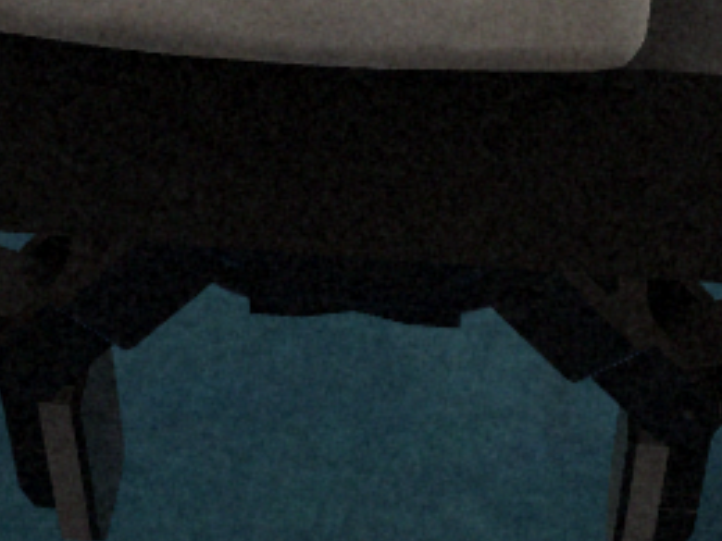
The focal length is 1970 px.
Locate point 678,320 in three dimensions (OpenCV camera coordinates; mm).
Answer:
(50, 8, 305)

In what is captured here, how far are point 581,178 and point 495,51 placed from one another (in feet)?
0.08

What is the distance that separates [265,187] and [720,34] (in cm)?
4.4

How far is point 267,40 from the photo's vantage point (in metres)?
0.16

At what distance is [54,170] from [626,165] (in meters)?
0.05

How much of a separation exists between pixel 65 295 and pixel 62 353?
0.050 feet

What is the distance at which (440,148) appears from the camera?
0.589 feet

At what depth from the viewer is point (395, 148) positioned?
180 millimetres

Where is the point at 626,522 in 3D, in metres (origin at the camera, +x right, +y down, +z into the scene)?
(0.043, 0.041, 0.318)

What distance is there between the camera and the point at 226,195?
7.33 inches

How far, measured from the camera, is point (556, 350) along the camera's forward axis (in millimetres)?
283

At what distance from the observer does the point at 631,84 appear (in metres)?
0.17

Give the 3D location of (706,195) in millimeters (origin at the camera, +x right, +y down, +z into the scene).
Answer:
(32, -7, 180)

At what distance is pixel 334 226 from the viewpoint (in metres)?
0.19

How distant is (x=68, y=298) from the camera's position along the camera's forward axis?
0.29 metres

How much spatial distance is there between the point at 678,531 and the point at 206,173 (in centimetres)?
16.3

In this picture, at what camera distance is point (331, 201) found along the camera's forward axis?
185mm
